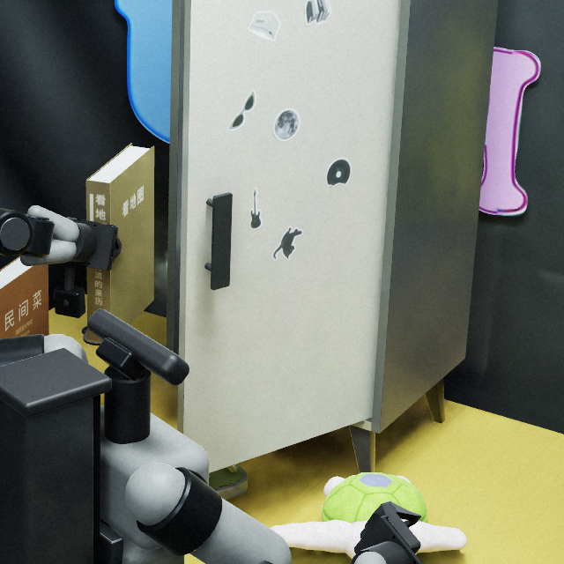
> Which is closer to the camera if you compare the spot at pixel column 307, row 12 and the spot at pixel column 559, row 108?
The spot at pixel column 307, row 12
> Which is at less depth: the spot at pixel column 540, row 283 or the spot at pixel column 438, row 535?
The spot at pixel column 438, row 535
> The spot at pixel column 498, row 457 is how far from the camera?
About 316 centimeters
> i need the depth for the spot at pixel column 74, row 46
About 350 centimeters
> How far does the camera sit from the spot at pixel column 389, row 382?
About 296 centimeters
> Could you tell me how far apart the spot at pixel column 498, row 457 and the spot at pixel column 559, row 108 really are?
About 60 centimeters
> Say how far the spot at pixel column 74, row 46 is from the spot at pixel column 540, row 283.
About 96 centimeters
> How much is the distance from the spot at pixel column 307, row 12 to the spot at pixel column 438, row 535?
About 80 centimeters
